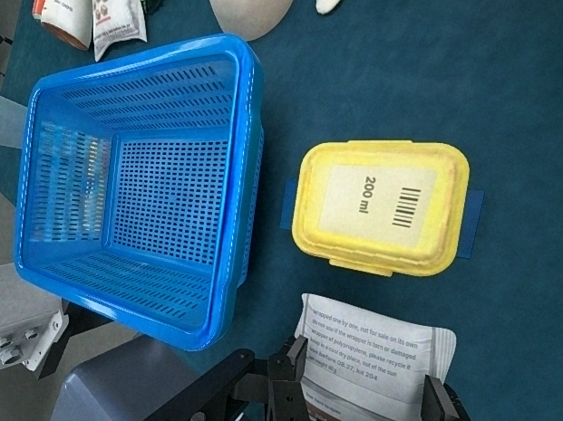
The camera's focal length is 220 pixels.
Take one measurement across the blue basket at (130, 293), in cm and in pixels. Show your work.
Real size ≈ 27.0 cm
Edges: (120, 323), (155, 47)
Size in pixels = √((155 - 120)² + (323 - 47)²) = 278 px
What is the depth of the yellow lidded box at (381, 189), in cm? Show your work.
Real size ≈ 7.7 cm
Edges: (370, 272), (389, 140)
Size in pixels = √((389 - 370)² + (272 - 140)²) = 133 px
Depth = focal length × real size / size in pixels = 220 × 7.7 / 133 = 12.7 cm
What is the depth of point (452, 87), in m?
0.20
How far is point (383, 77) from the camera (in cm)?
22.5
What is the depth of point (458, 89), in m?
0.20
